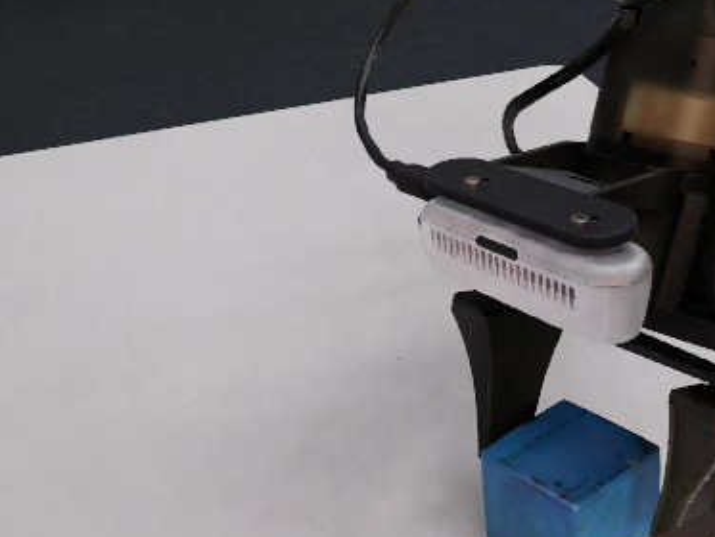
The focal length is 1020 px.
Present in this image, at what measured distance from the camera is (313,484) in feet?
1.565

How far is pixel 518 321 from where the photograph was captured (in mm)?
414

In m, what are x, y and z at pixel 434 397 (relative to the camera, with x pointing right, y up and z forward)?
(0.040, -0.067, 0.527)

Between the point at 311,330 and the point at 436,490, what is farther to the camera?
the point at 311,330

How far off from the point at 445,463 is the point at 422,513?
0.036 meters

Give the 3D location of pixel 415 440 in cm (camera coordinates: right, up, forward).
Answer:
(2.8, -8.4, 49.8)

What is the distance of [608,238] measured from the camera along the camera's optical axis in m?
0.287

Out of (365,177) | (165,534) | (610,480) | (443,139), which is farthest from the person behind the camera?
(443,139)

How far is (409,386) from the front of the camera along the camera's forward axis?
540mm

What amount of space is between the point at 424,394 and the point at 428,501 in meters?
0.085

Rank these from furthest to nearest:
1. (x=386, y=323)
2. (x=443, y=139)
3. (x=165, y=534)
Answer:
(x=443, y=139)
(x=386, y=323)
(x=165, y=534)

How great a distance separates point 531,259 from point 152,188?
0.587m

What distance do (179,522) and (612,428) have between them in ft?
0.653

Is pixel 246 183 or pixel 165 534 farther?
pixel 246 183

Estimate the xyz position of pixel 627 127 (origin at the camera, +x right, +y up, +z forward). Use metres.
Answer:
(0.091, 0.047, 0.346)

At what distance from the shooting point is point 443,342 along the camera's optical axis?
0.574 meters

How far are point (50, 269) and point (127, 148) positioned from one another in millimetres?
240

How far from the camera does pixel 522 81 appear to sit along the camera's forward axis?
0.967 m

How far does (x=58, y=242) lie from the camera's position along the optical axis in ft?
2.511

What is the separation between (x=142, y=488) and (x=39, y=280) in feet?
0.882

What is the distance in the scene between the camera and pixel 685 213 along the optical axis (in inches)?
13.20

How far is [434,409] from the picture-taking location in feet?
1.701

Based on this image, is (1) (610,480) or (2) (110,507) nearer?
(1) (610,480)
